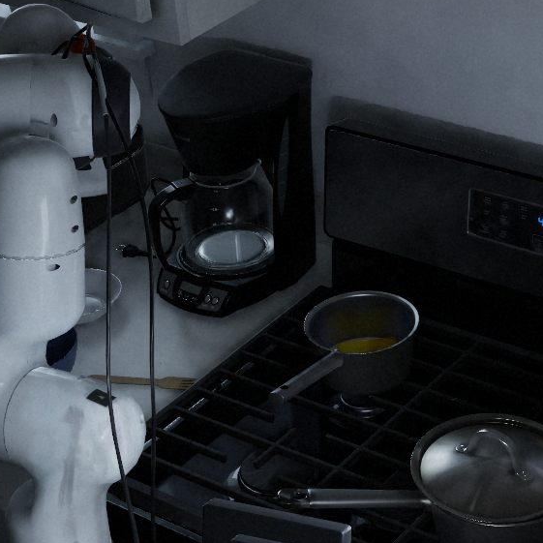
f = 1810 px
### Which of these two is further from the camera: the stove grate located at (x=540, y=359), the steel pot lid located at (x=449, y=468)? Format: JSON
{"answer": "stove grate"}

### From this vantage point, how far off is the black coffee maker located at (x=253, y=113), in m? Format: JSON
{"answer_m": 2.60}

### Please report how much more distance separates the camera from point (x=417, y=321) than from point (x=535, y=491). Answer in m. Format: JSON
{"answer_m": 0.37}

### distance from camera to the small steel pot located at (x=397, y=365), in m? Format: JSON
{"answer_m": 2.42}

### Is point (x=125, y=398) nearer the camera than point (x=144, y=497) is? Format: JSON
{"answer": true}

